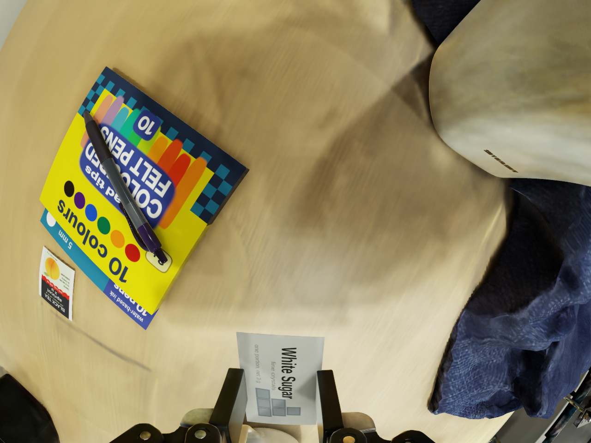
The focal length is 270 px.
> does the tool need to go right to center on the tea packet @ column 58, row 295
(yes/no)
No.
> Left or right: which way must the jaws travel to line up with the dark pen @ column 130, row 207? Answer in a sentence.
Relative to my fingers, the dark pen @ column 130, row 207 is on my left.
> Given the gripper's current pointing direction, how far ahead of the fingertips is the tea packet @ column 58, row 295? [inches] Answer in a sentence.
Along the tool axis, the tea packet @ column 58, row 295 sits beyond the tool tip by 3.3in.
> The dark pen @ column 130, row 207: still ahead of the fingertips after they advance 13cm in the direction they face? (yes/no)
No.
